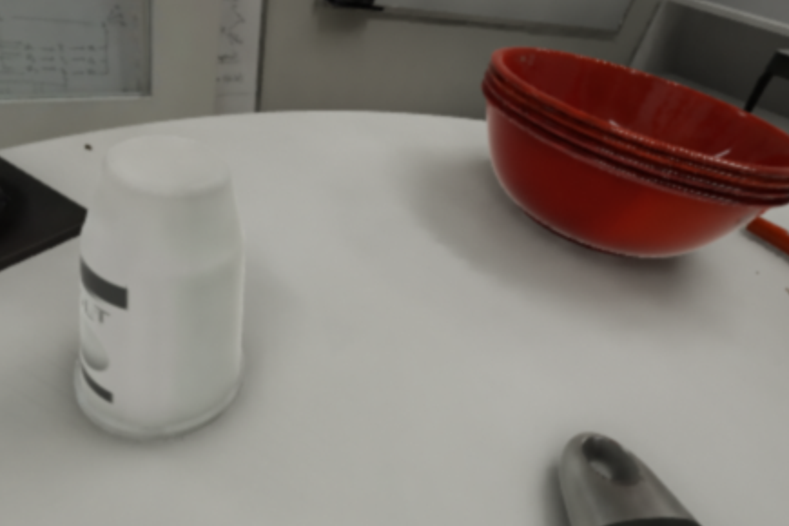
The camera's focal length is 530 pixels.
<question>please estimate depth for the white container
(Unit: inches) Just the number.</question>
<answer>5.0</answer>
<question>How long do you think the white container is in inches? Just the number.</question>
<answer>3.1</answer>
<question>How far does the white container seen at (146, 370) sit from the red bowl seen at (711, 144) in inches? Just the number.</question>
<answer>13.1</answer>
